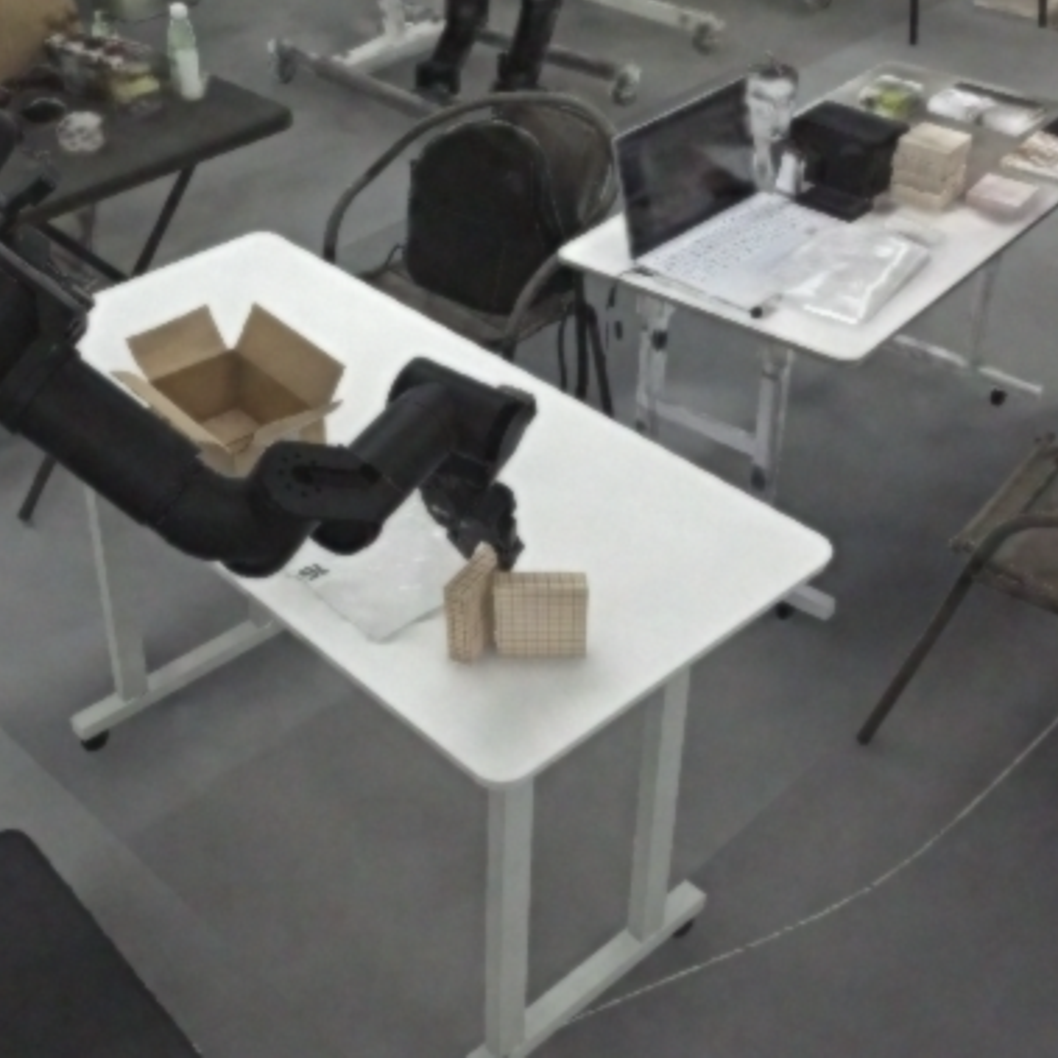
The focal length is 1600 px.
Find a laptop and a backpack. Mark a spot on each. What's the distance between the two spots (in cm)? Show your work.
Laptop: pixel (716, 210), depth ~ 296.5 cm
Backpack: pixel (453, 188), depth ~ 319.4 cm
Gap across the image ~ 48.5 cm
Depth gap = 319.4 - 296.5 = 22.9 cm
Total distance = sqrt(gap across the image**2 + depth gap**2) = sqrt(48.5**2 + 22.9**2) = 53.6 cm
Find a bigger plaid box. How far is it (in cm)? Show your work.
Pixel: (548, 609)
Edge pixels: (494, 615), (586, 615)
Apparent span = 586 - 494 = 92 px
Real span ~ 10.3 cm
Depth = focal length * real span / apparent span = 1600 * 10.3 / 92 = 179.1 cm
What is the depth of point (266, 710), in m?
2.89
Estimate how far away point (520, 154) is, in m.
3.12
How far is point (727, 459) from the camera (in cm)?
350.9
